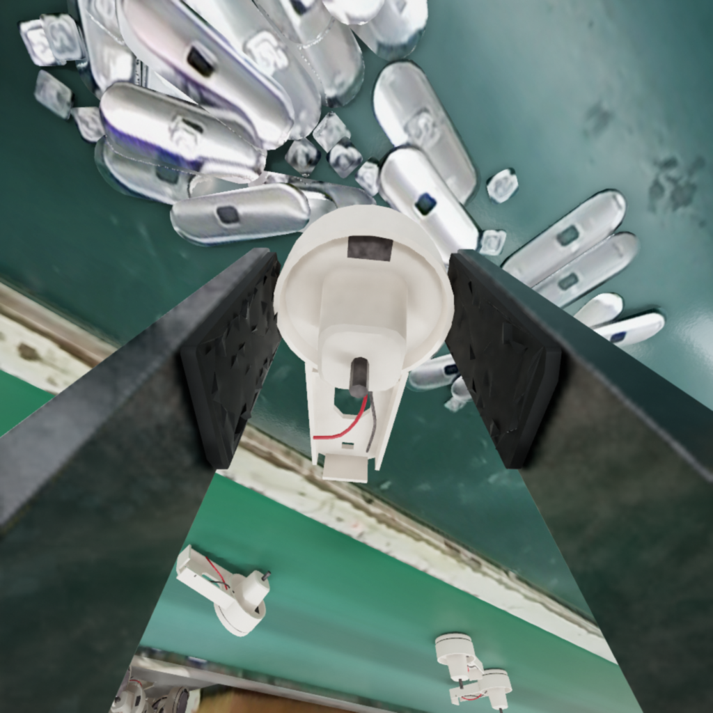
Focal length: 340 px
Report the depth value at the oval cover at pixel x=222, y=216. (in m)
approximately 0.128 m
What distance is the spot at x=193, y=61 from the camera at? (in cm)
approximately 10.0 cm
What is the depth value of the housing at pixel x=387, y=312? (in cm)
approximately 7.0 cm
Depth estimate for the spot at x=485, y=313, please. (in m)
approximately 0.062 m
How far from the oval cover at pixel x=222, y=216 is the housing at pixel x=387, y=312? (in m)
approximately 0.092 m
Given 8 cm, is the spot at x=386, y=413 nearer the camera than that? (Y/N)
N
